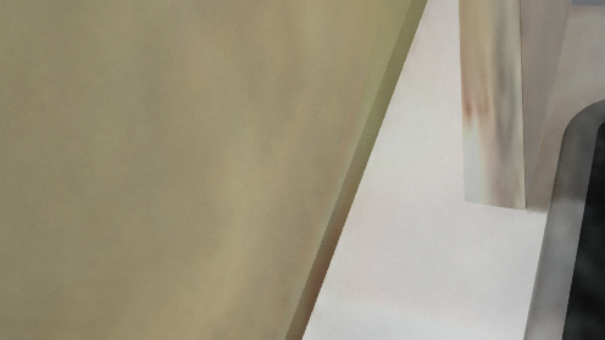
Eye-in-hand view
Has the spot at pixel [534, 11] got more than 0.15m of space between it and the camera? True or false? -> True
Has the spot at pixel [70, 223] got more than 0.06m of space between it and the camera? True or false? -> True
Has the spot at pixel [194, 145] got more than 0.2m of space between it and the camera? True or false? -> False
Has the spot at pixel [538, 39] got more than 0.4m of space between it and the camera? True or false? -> False
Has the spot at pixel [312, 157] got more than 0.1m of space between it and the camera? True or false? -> True
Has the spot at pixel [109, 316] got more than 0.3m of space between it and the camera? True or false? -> False
